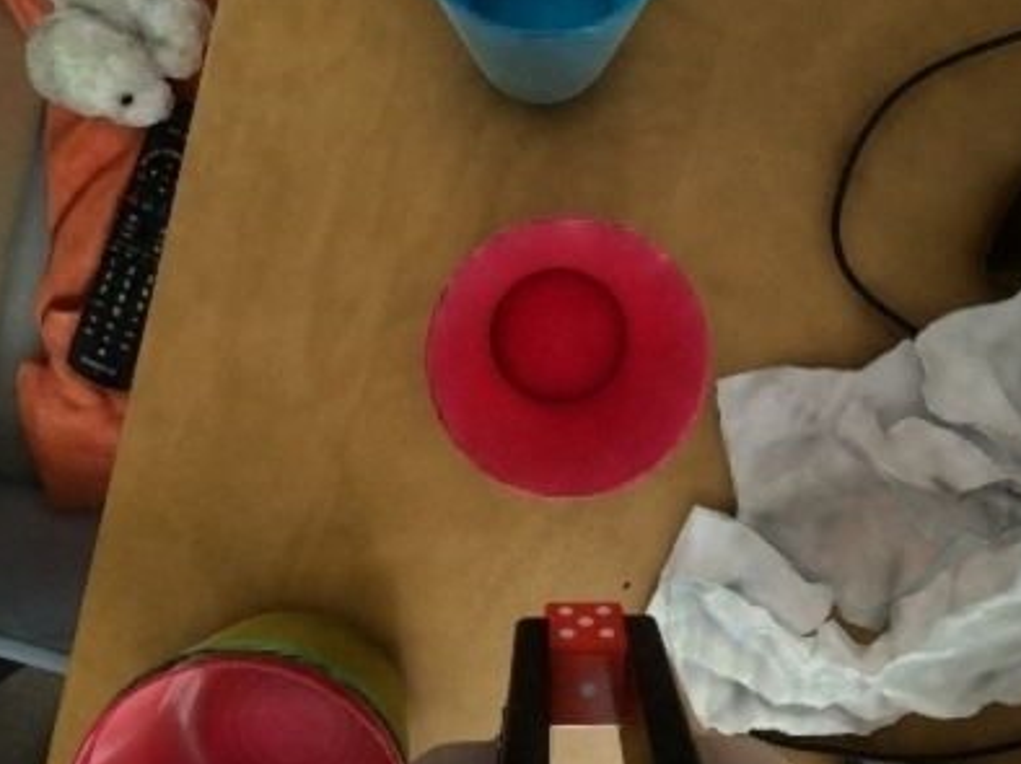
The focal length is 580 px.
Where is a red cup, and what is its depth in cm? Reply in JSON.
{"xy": [586, 361], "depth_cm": 23.6}
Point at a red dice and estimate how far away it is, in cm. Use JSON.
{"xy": [586, 659], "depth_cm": 9.7}
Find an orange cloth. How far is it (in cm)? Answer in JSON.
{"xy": [63, 457], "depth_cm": 43.4}
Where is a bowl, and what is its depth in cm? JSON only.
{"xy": [366, 674], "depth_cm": 21.9}
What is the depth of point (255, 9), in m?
0.219
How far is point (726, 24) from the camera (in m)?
0.223
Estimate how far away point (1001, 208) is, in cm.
23.3
